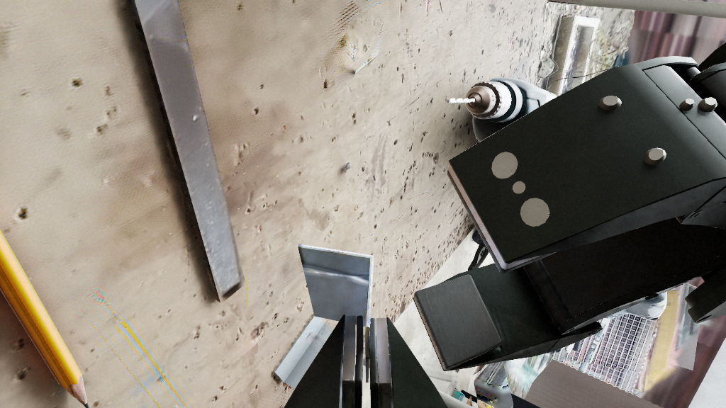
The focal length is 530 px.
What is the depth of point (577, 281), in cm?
17.5
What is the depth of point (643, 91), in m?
0.107
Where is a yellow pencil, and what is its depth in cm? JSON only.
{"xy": [19, 297], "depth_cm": 16.8}
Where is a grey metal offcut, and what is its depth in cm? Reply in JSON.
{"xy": [342, 285], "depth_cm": 14.0}
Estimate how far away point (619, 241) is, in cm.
17.3
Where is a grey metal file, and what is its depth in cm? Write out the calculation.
Position in the image: (190, 147)
Edge pixels: (172, 152), (211, 141)
Size in the image = sqrt((211 - 172)^2 + (152 - 141)^2) = 41 px
Physical size ≈ 1.7 cm
Distance from the camera = focal length * physical size / size in the image = 530 * 1.7 / 41 = 22.0 cm
